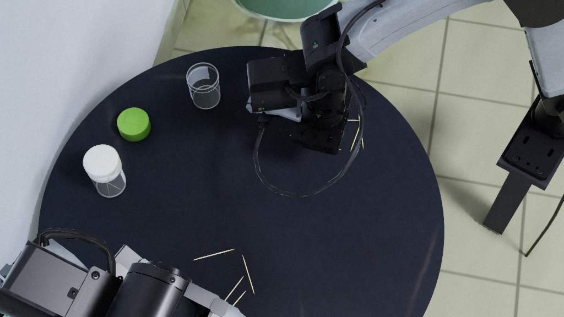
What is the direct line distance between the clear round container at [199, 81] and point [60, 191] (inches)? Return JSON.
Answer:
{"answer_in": 10.7}
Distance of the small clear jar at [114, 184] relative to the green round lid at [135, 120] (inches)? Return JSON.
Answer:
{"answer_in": 4.6}
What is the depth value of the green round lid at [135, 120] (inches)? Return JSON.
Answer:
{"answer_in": 48.0}
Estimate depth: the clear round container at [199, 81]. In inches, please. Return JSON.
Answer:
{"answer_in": 49.5}
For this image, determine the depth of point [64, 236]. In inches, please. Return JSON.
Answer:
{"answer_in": 24.9}
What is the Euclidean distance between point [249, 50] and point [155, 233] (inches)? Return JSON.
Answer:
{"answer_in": 13.7}
